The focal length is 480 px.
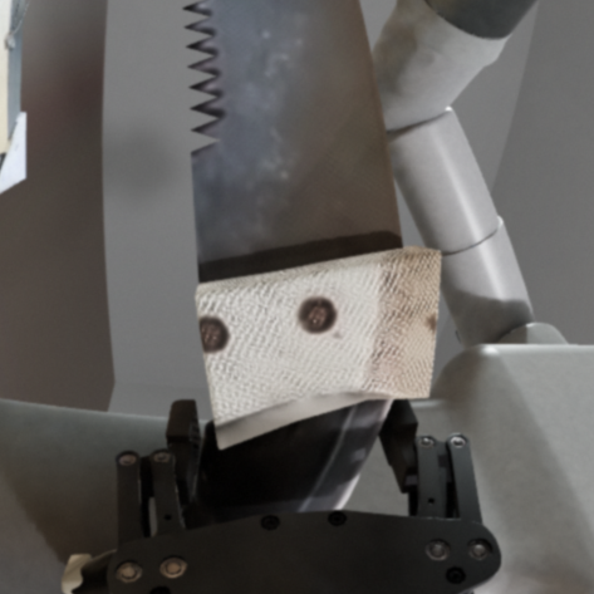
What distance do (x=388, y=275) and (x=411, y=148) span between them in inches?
12.55

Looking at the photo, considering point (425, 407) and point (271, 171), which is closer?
point (271, 171)

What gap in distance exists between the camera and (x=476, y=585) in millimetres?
88

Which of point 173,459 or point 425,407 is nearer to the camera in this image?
point 173,459

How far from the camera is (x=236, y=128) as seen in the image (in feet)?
0.45

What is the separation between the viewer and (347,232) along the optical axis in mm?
146

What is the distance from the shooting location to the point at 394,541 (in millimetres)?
101

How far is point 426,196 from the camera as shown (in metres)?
0.43

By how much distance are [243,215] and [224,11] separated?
6.5 centimetres

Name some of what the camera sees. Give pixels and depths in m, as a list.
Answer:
- pruning saw (303, 372): 0.135 m

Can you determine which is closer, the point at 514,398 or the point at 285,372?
the point at 285,372

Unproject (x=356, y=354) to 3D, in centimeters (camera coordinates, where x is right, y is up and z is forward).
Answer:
(1.7, -1.7, 13.6)

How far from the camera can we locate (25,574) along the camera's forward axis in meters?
0.18

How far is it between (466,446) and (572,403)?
0.707ft

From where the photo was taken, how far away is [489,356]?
0.33 metres

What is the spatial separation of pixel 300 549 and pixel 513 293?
42.1cm

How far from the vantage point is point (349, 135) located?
0.14 metres

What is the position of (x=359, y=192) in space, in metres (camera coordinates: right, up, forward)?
(0.020, 0.032, 0.145)
